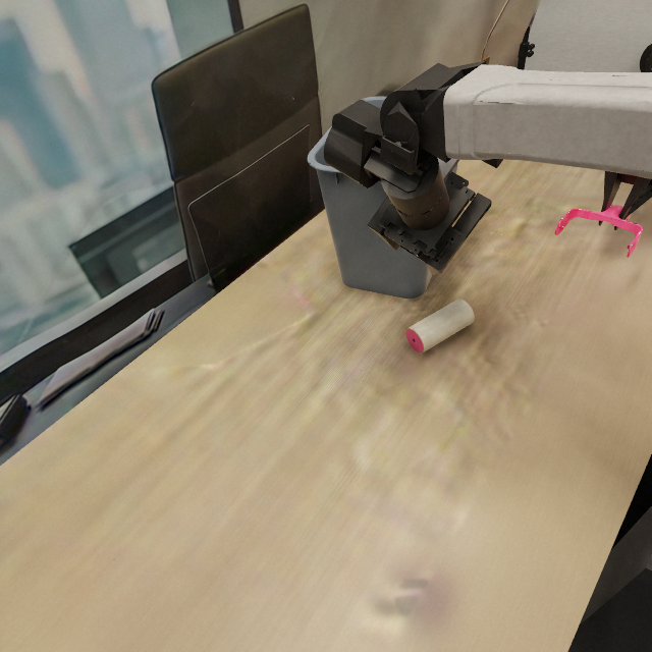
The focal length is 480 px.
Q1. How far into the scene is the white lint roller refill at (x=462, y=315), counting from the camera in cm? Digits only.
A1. 71.6

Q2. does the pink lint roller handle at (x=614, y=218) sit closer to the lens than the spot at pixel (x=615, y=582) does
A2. nope

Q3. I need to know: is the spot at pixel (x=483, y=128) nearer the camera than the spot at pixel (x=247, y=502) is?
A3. yep

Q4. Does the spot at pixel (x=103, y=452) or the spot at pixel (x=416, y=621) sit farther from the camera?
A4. spot at pixel (x=103, y=452)

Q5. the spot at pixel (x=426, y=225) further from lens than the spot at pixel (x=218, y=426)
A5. nope

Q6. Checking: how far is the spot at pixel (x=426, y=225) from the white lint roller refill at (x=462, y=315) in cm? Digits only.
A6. 22.8

